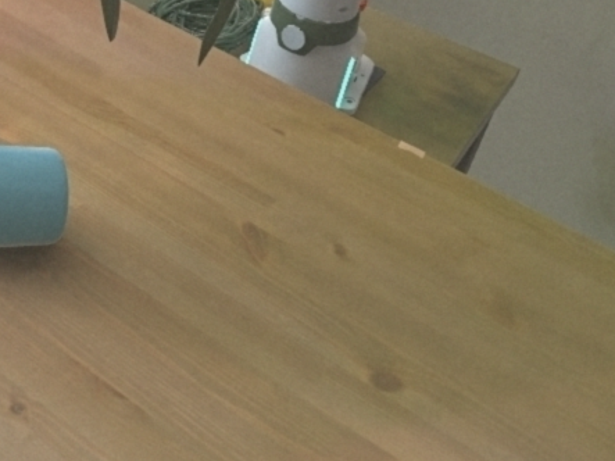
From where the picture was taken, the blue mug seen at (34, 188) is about 27.7 in away.
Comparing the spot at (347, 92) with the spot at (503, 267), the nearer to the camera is the spot at (503, 267).
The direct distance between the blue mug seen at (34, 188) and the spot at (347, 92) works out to 28.3 in.
